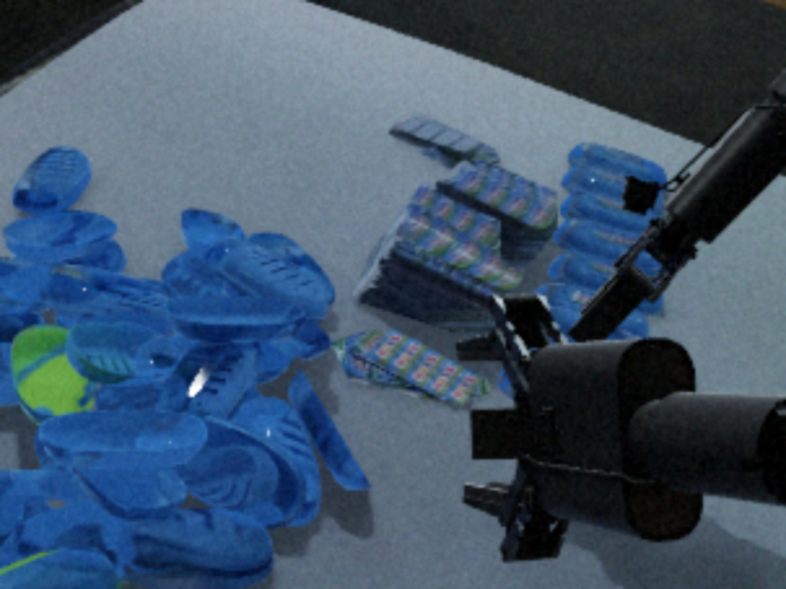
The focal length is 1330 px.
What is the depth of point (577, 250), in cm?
133.1
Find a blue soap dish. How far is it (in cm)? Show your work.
Pixel: (343, 457)
Edges: (293, 381), (357, 490)
Span in pixels = sqrt((357 - 293)^2 + (490 - 381)^2) = 126 px
Physical span: about 9.9 cm
Distance = focal length * physical span / span in pixels = 1330 * 9.9 / 126 = 104.5 cm
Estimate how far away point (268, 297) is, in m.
1.09
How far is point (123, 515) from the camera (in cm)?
85.6
